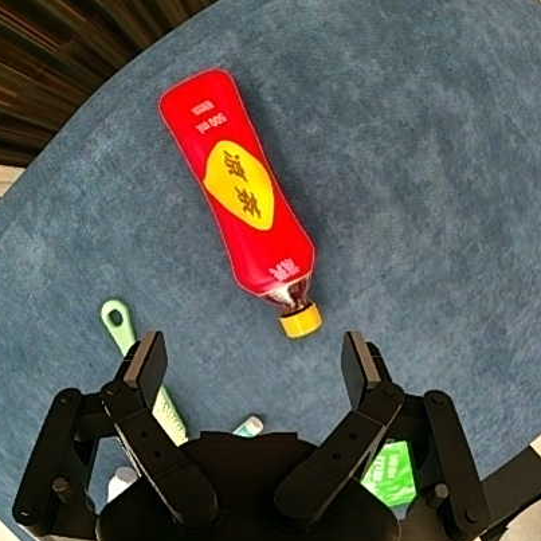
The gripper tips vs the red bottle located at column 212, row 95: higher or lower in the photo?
lower

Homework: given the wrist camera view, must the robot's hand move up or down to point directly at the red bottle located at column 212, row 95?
up

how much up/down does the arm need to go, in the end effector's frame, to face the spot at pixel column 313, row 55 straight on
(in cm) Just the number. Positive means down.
-16.9

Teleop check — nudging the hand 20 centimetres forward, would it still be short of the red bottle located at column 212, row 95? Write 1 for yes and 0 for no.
0

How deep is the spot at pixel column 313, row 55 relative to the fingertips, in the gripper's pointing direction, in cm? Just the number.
19.8

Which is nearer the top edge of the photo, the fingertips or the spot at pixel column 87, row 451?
the fingertips

